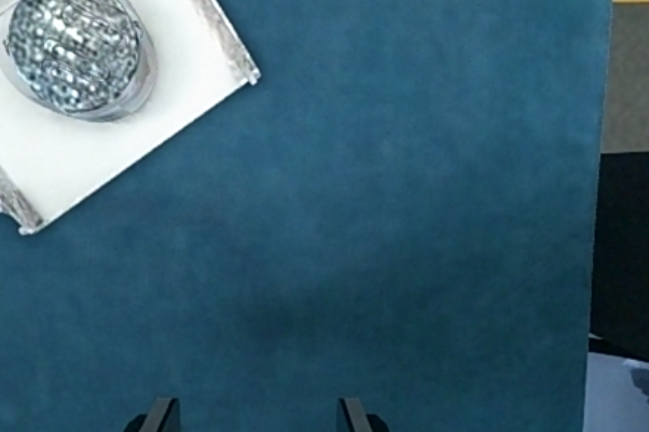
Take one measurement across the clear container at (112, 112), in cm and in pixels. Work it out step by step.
True span ≈ 6.5 cm
Edges: (9, 81), (132, 7)
Span in pixels = √((132 − 9)² + (81 − 7)²) = 144 px
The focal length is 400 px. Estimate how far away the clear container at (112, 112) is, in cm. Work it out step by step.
Depth = focal length × true span / span in pixels = 400 × 6.5 / 144 = 18.1 cm
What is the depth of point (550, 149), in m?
0.23
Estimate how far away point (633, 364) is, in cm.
41.3
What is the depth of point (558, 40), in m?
0.22
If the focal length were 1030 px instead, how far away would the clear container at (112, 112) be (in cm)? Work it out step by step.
Depth = focal length × true span / span in pixels = 1030 × 6.5 / 144 = 46.5 cm
